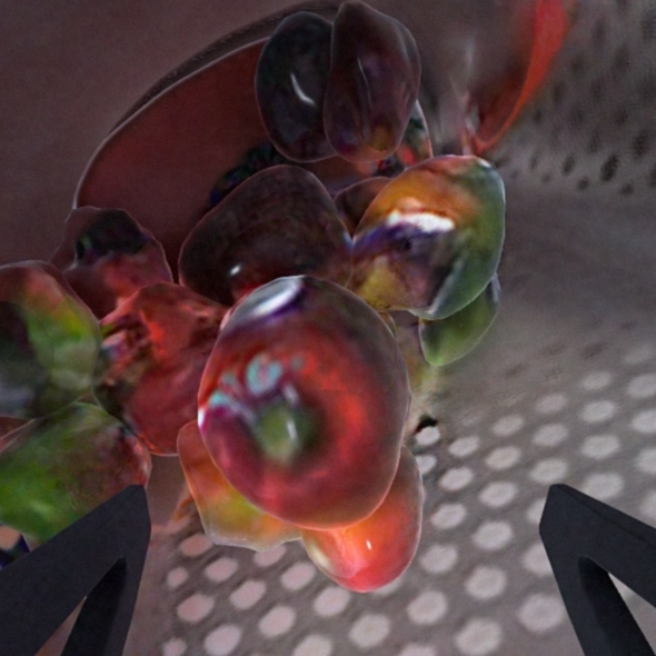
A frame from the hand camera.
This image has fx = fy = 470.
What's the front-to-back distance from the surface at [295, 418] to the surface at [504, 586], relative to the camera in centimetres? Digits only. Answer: 7.3
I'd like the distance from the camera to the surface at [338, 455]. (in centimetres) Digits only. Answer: 12.2
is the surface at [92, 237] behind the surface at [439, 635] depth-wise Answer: yes
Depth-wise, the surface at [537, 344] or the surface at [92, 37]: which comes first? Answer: surface at [92, 37]
